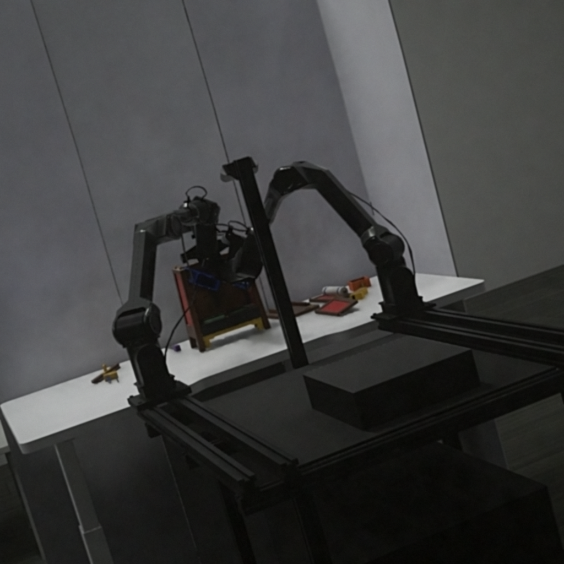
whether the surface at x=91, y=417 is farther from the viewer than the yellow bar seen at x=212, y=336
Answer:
no
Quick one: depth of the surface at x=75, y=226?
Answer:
315 centimeters
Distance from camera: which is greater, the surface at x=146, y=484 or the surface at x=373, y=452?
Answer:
the surface at x=146, y=484
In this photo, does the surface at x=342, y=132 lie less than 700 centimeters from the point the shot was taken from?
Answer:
yes
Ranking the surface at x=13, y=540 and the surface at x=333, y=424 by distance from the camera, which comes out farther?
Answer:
the surface at x=13, y=540
